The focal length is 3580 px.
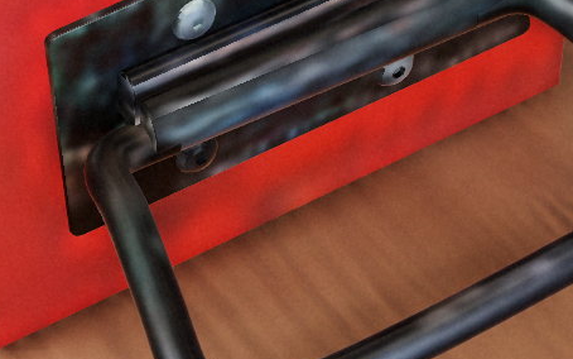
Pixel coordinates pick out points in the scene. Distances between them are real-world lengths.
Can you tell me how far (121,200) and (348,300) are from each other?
0.199 ft

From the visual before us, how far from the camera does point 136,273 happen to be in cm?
53.2

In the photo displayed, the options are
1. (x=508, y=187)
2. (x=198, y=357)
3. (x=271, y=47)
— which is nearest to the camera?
(x=198, y=357)

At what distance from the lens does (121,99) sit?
1.806 feet

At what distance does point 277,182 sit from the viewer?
592mm

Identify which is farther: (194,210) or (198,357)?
(194,210)

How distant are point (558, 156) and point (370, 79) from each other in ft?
0.14

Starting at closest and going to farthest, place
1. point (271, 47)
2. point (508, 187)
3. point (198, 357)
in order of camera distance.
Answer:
point (198, 357) → point (271, 47) → point (508, 187)

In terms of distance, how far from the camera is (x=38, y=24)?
532 mm

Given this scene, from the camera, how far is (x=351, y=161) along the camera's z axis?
0.60m

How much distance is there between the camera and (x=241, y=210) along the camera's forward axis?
591mm

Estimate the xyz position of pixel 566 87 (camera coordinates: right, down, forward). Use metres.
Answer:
(0.048, -0.016, 0.621)

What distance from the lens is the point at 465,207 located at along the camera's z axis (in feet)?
1.97

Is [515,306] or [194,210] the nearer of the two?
[515,306]

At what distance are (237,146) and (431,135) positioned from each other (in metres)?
0.04

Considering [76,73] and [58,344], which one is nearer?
[76,73]

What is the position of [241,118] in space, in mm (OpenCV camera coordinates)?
(-7, -10, 557)

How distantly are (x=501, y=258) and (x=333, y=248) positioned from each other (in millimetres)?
28

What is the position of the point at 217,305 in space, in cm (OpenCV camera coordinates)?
(-1.1, 2.1, 58.6)

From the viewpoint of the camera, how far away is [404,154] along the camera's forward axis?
1.995 ft

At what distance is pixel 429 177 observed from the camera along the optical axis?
60.6cm
